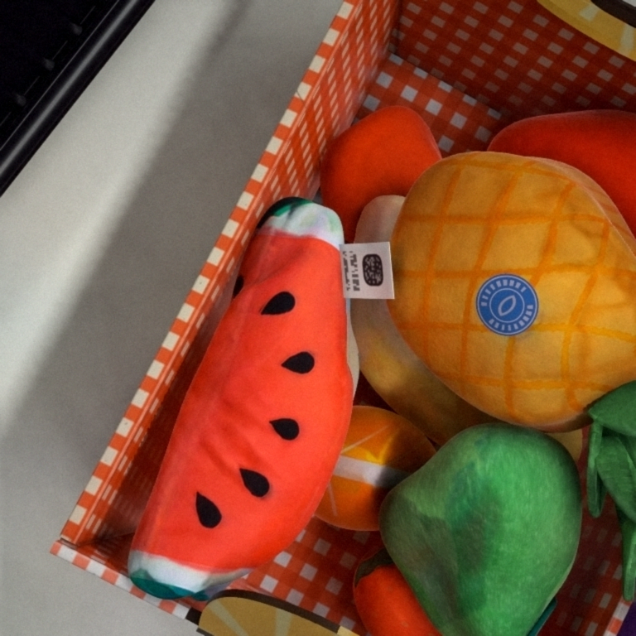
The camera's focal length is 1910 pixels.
quick q: the spot at (156, 127) farther from cam than the red watermelon plush at pixel (281, 436)? Reply YES or NO.
Answer:
YES.
How far is it from the green plush at pixel (503, 575) over to the red watermelon plush at pixel (281, 436)? [inches] Answer in a sentence.
Answer:
It's about 3.4 inches.
In this picture, how far from the camera is the green plush at pixel (503, 575)? [inches] Tell me briefly.
Answer:
Roughly 24.5 inches from the viewpoint.
How far off is the spot at (497, 368) from whoever took this picture? [inches] Answer in a sentence.
Answer:
Its depth is about 23.9 inches.
How far away does the spot at (496, 575) sit from the point where this was shot? [inches] Tell me briefly.
Answer:
Estimated at 24.5 inches.
Distance from camera to the spot at (530, 632): does it exceed 10 inches? Reply YES or NO.
Answer:
YES.
Camera-to-spot at (100, 621) range? [inches] Tell me briefly.
Answer:
Somewhere near 27.9 inches.
The spot at (413, 545) — depth? [inches] Tell me briefly.
Answer:
25.3 inches from the camera.
